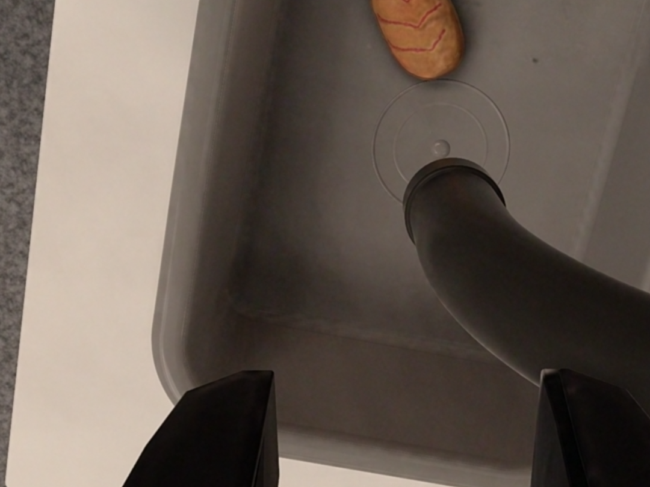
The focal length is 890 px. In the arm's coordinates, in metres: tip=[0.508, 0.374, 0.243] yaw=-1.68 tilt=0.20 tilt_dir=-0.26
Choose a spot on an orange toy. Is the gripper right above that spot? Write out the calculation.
Orange toy: pixel (412, 29)
Where the gripper would land: (371, 130)
Error right in the picture ≈ 0.015 m
Error up in the picture ≈ 0.042 m
Picture right, in the arm's axes = (cos(yaw), sin(yaw)) = (cos(-1.68), sin(-1.68)) = (-0.109, -0.994)
Picture up, in the arm's axes = (-sin(yaw), cos(yaw)) = (0.994, -0.109)
Move = error right * picture right + error up * picture up = 0.015 * (-0.109, -0.994) + 0.042 * (0.994, -0.109) = (0.040, -0.019) m
Target = tip + move = (0.508, 0.374) + (0.040, -0.019) = (0.548, 0.355) m
Distance to move = sqrt(0.040^2 + (-0.019)^2) = 0.044 m
Lined up (within 0.02 m)? 0.044 >= 0.02, so no
